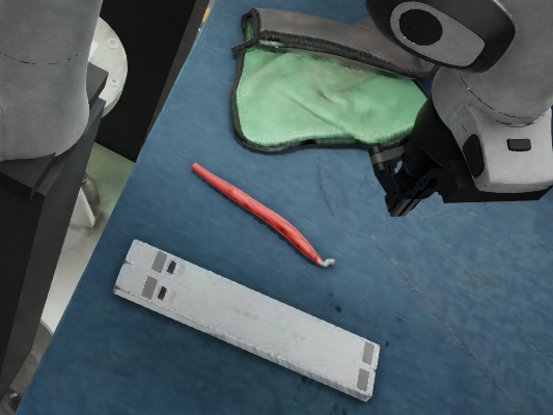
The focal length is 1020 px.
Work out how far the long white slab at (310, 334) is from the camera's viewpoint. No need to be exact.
103 cm
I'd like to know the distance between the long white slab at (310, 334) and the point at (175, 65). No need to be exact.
74 cm
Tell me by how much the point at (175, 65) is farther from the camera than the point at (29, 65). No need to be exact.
74 cm
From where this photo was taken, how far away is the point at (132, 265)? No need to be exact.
101 cm
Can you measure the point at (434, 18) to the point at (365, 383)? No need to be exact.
43 cm
